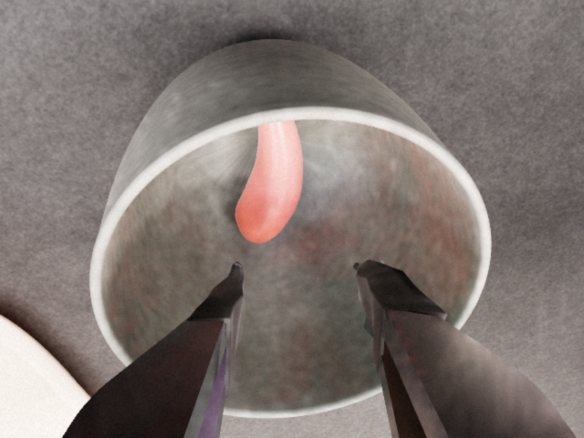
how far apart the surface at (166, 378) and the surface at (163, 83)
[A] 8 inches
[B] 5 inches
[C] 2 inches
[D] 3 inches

[B]

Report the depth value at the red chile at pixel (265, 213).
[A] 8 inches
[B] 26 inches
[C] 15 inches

[A]

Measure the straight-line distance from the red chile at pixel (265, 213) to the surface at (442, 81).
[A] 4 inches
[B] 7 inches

[A]

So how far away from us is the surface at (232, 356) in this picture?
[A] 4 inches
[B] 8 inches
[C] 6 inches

[C]

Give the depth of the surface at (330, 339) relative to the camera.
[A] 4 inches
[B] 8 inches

[B]

